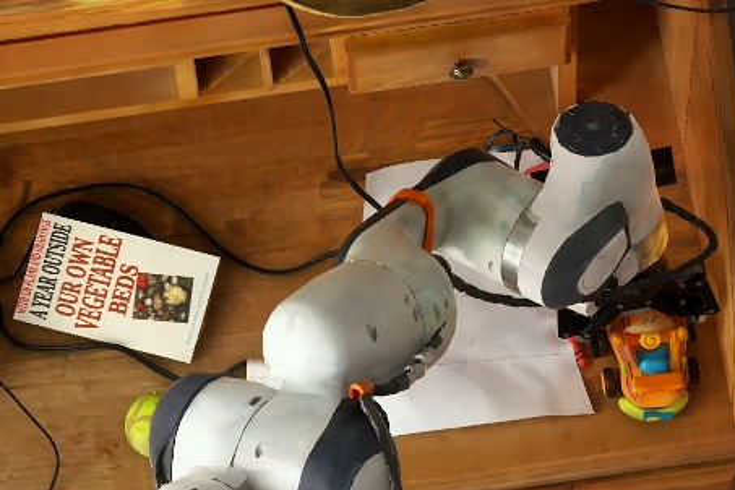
Query: What distance is the white paperback book located at (171, 297) from the camera at?
Result: 384 cm.
Query: Is the white paperback book located at (171, 297) small enough across to fit a 5 cm opening?
Result: No.
Query: Could you tell me how long the white paperback book located at (171, 297) is in the real world?
Result: 18 cm.
